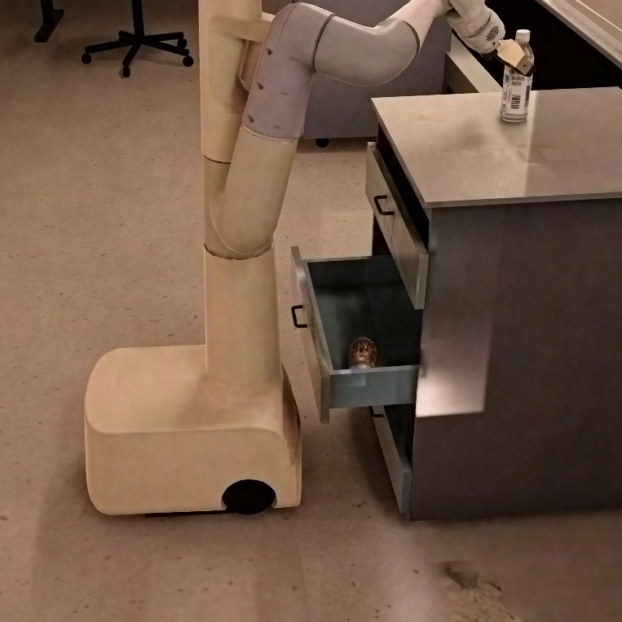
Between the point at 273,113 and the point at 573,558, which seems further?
the point at 573,558

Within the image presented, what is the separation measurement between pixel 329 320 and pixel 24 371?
1025mm

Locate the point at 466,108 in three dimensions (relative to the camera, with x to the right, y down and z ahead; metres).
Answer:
(0.364, -0.473, 2.258)

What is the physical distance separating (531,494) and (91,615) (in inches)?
40.48

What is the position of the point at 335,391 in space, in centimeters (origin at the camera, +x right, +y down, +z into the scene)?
(5.2, 17.4, 208.3)

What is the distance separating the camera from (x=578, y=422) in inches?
85.34

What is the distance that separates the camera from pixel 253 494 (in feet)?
7.515

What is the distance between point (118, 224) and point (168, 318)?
2.392 feet

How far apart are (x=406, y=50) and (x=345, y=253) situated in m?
1.796

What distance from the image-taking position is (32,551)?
2.236 meters

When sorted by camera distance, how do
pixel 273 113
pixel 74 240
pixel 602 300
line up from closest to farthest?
pixel 273 113 → pixel 602 300 → pixel 74 240

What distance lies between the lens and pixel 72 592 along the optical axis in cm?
213.4

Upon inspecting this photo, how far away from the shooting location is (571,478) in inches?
88.60

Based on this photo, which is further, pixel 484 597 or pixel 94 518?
pixel 94 518

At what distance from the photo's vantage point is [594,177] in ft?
6.312

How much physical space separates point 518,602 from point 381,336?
2.197 feet

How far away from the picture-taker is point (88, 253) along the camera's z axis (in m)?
3.474

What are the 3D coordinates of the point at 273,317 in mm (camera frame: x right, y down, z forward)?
(-85, 15, 2184)

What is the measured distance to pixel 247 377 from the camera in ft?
7.247

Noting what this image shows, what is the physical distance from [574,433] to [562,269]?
430 mm

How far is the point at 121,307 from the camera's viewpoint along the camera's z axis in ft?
10.360

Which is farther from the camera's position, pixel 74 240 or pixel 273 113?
pixel 74 240

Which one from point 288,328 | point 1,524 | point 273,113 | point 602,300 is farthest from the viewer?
point 288,328
